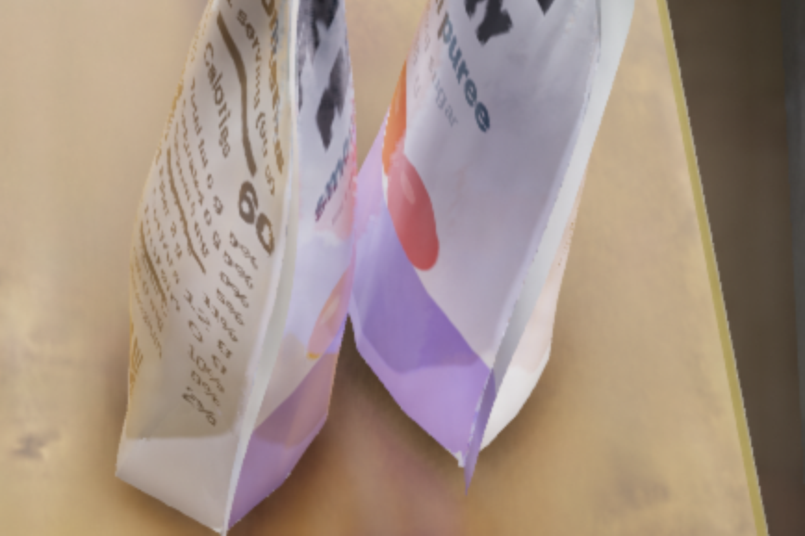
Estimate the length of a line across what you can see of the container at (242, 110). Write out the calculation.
True span ≈ 2.9 cm
Edges: (142, 189), (357, 204)
Span in the image = √((357 − 142)² + (204 − 189)²) = 216 px
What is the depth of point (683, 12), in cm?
170.1
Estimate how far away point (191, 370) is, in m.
0.38
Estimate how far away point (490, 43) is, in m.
0.36
